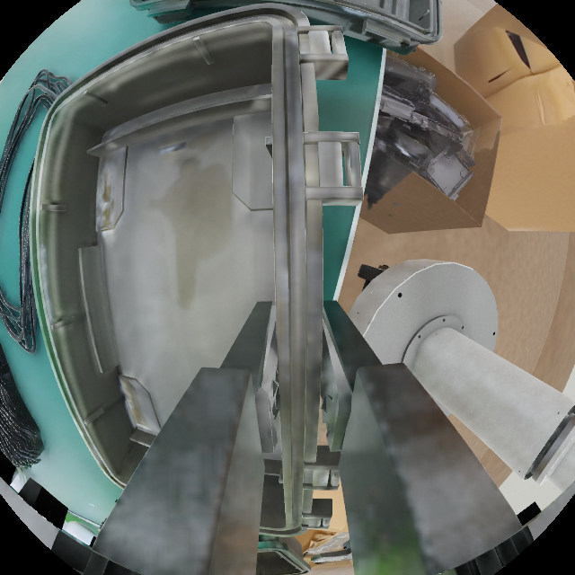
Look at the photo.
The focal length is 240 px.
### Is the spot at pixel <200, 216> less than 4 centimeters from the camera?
no

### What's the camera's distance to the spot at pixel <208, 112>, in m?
0.061 meters

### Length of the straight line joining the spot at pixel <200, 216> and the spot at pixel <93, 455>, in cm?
11.8 centimeters

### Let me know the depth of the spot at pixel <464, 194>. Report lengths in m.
0.478 meters

